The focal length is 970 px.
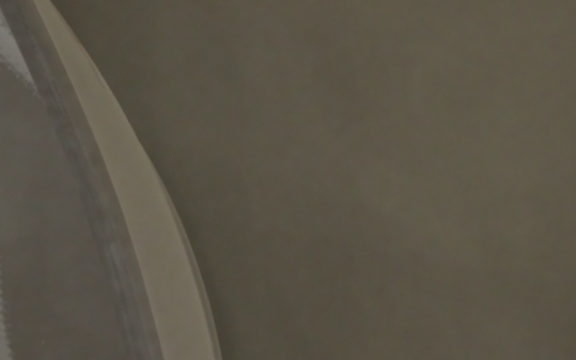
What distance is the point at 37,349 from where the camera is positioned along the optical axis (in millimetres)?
180

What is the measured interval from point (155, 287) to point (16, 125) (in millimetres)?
82

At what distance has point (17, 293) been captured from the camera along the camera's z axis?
0.597 ft

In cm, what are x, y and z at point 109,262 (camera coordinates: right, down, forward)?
(-1.6, 0.7, 8.9)

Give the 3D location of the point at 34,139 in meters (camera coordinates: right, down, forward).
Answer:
(-0.042, -0.007, 0.166)

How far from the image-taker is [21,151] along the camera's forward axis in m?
0.171

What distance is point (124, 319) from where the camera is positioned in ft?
0.292

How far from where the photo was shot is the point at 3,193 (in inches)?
7.07

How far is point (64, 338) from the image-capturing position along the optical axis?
6.68 inches

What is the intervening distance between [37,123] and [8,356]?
5.3 centimetres

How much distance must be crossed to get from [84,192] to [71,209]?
72mm

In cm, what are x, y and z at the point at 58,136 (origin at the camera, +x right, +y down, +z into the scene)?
(-2.1, -0.4, 9.2)

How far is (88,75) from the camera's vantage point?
11.2cm

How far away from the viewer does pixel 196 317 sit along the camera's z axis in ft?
0.381

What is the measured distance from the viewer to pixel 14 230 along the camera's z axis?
0.585 ft
